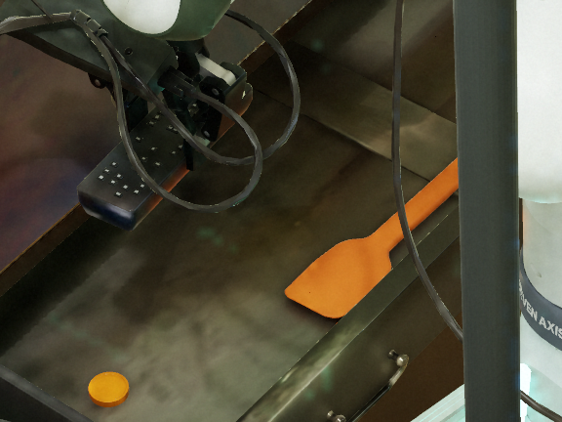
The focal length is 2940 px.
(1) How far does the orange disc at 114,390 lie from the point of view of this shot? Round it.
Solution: 229 cm.
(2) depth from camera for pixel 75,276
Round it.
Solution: 238 cm.
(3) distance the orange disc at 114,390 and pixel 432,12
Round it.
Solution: 51 cm.
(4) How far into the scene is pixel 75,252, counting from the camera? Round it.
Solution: 240 cm.
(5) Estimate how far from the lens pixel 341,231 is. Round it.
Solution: 241 cm.
